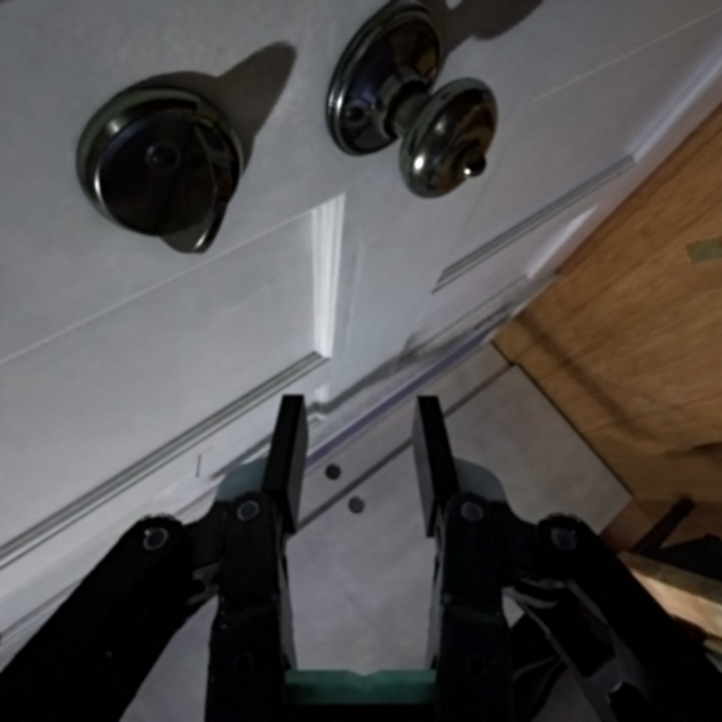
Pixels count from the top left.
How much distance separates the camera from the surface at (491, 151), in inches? 12.4in.
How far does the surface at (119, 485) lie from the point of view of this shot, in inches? 16.3in.
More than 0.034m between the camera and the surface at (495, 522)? Yes.
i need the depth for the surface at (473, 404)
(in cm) 159.5cm.
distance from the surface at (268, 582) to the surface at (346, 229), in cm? 24.1cm.
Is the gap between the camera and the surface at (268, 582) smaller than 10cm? Yes.
